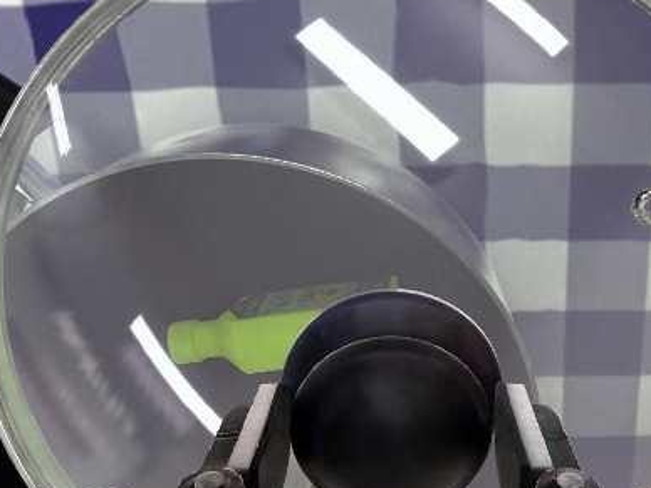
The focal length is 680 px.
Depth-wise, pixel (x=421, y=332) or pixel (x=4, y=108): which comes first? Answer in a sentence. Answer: Between pixel (x=421, y=332) and pixel (x=4, y=108), the one more in the foreground is pixel (x=421, y=332).
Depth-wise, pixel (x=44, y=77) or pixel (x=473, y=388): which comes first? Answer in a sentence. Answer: Between pixel (x=44, y=77) and pixel (x=473, y=388), the one more in the foreground is pixel (x=473, y=388).
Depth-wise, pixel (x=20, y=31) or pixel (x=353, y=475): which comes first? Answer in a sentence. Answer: Between pixel (x=20, y=31) and pixel (x=353, y=475), the one more in the foreground is pixel (x=353, y=475).
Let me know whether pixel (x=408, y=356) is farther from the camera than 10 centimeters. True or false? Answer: True
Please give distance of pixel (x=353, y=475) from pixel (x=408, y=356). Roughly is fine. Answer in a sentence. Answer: The distance separating pixel (x=353, y=475) and pixel (x=408, y=356) is roughly 3 centimeters.
